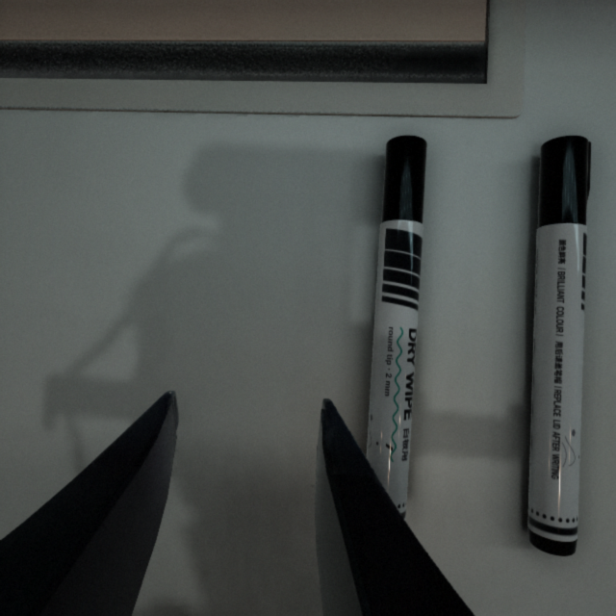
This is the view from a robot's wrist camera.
gripper translation to the whiteboard marker @ (556, 453)	9.9 centimeters right, 3.8 centimeters down, 2.0 centimeters forward
the point at (274, 97) lateral offset from the jaws	0.3 centimeters right
vertical TCP jog to the point at (420, 22) in wrist frame	8.6 centimeters up
